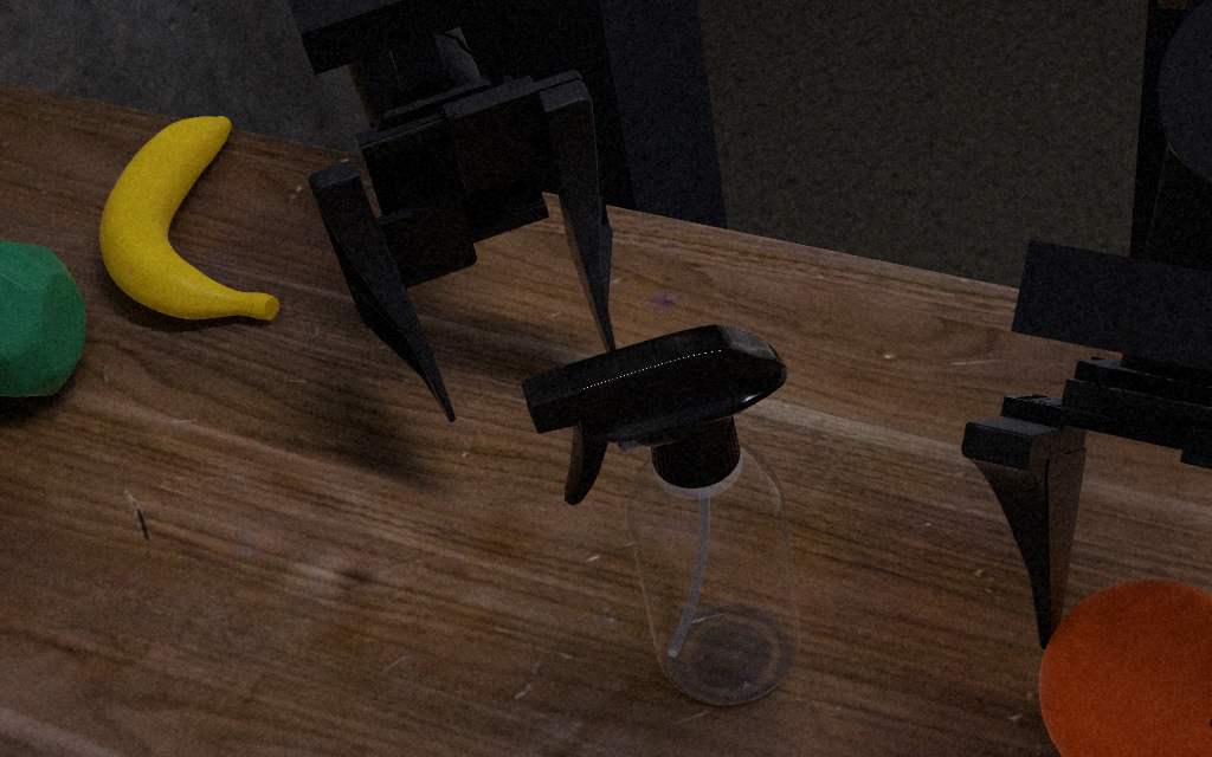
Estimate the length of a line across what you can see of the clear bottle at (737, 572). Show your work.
Actual span ≈ 5.9 cm
Opposite edges: (641, 588), (792, 563)
Apparent span = √((792 − 641)² + (588 − 563)²) = 153 px
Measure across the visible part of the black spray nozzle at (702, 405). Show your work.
Actual span ≈ 7.8 cm
Opposite edges: (571, 443), (784, 383)
Apparent span = √((784 − 571)² + (443 − 383)²) = 221 px
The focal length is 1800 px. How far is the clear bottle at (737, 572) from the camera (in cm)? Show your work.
Distance = focal length × actual span / apparent span = 1800 × 5.9 / 153 = 69.4 cm
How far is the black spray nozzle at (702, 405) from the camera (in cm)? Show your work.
Distance = focal length × actual span / apparent span = 1800 × 7.8 / 221 = 63.5 cm
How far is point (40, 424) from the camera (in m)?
0.91
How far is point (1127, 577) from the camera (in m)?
0.74
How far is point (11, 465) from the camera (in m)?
0.89
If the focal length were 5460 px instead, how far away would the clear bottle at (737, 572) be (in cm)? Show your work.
Distance = focal length × actual span / apparent span = 5460 × 5.9 / 153 = 210.5 cm
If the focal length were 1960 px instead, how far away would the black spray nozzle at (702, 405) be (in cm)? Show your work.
Distance = focal length × actual span / apparent span = 1960 × 7.8 / 221 = 69.2 cm
